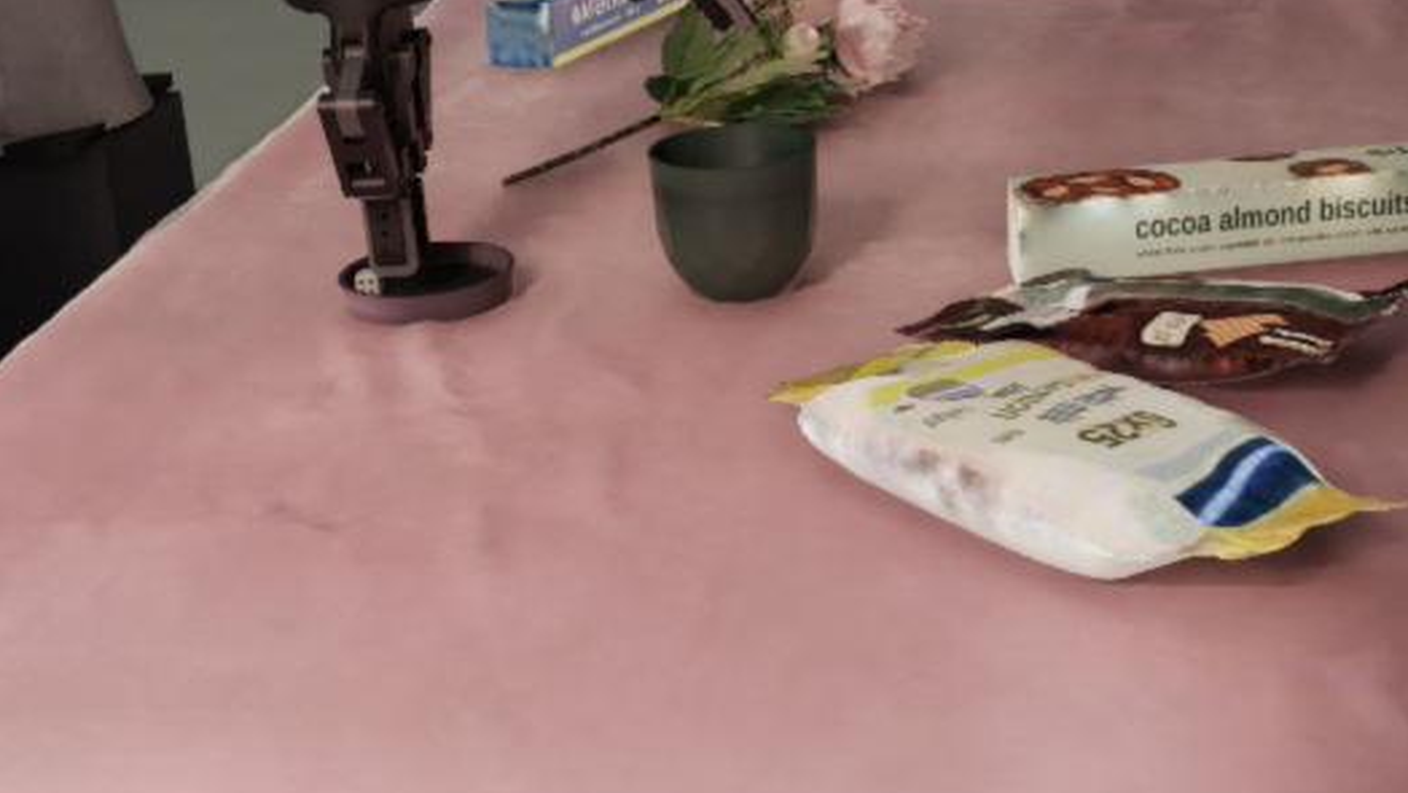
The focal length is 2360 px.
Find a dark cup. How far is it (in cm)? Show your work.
Pixel: (726, 208)
Endpoints: (655, 217), (818, 210)
Size in pixels = √((818 − 655)² + (217 − 210)²) = 163 px
Physical size ≈ 7.4 cm
Depth = focal length × physical size / size in pixels = 2360 × 7.4 / 163 = 107.1 cm
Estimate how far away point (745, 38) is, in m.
1.35
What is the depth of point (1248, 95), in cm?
135.9
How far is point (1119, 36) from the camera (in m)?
1.52
